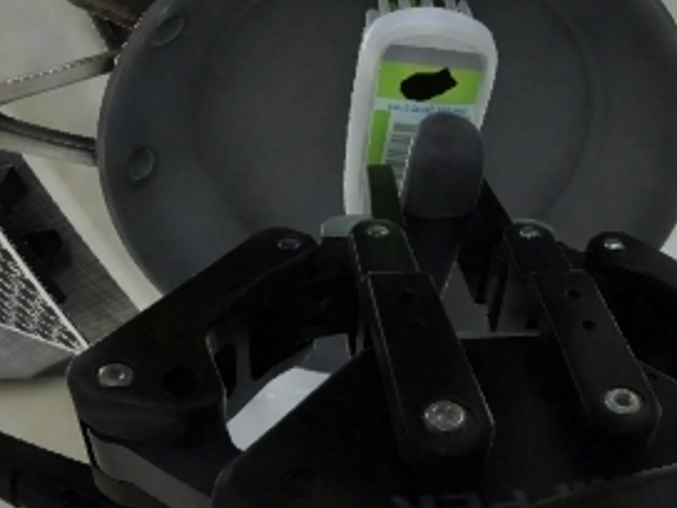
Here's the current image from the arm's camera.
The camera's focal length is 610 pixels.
### Which is more close to camera, the white green brush located at (x=424, y=51) or point (x=80, y=287)? Return JSON.
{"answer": "white green brush located at (x=424, y=51)"}

### Point (x=90, y=491) is how far from the camera, in mm? Return JSON.
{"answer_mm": 103}

### Estimate depth: point (x=6, y=494). In mm, please. Return JSON.
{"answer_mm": 98}

### Tell me how far into the scene point (x=623, y=402) sits, measured from the camera. In mm, please. Return JSON.
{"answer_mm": 78}

### Ranking point (x=277, y=113) and point (x=620, y=43) by distance from the camera, which comes out farther? Return JSON.
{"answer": "point (x=277, y=113)"}

